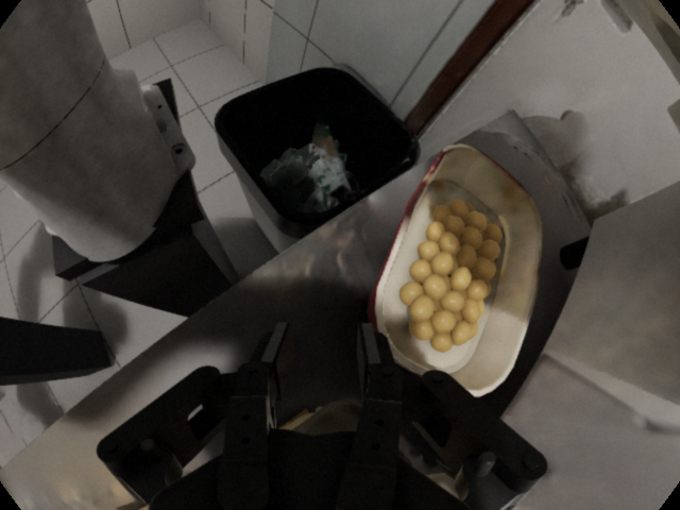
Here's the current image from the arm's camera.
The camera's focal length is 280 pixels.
1. how far left or right do the fingers have to go to be in line with the dough ball at column 459, row 284
Measure in cm.
12.3 centimeters to the right
2. does the gripper need to shift left to line up with point column 296, row 344
Return a boolean.
true
3. what's the in-plane offset to point column 301, row 216 from the tool tip's line
Measure in cm.
6.7 centimeters to the left, 1.2 centimeters up
4. What distance is point column 166, row 255 from the robot's fingertips? Measure in cm.
21.1 centimeters
5. Determine the vertical component, in the gripper camera image, of point column 296, row 344's offset from the gripper's pointing line. Measure in cm.
5.7 centimeters down
